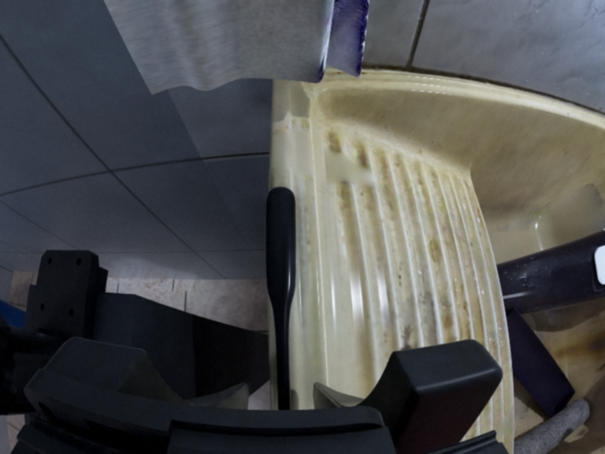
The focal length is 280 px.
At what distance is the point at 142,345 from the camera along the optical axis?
17.8 centimetres

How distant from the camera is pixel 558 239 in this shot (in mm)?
422

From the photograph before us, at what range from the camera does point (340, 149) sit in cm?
27.2

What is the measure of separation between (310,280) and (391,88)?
21.4 centimetres

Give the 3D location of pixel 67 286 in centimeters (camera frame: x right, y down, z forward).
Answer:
(-18.2, 4.6, 16.5)

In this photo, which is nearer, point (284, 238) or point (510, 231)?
point (284, 238)

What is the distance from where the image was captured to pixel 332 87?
264mm

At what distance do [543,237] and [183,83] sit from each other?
2.240ft

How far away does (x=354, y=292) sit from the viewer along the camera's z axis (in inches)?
8.40

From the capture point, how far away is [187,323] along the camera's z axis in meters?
0.265

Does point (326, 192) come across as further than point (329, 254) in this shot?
Yes

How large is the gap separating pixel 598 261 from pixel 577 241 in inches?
2.17

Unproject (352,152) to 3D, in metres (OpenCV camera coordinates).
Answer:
(0.051, -0.076, 0.280)

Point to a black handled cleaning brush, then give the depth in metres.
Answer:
(280, 237), 0.178 metres

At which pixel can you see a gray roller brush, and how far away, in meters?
[538, 440], 0.241 meters

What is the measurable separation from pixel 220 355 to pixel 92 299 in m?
0.229

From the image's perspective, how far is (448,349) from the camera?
44 millimetres

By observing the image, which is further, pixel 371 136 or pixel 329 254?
pixel 371 136

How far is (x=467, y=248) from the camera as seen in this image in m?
0.291
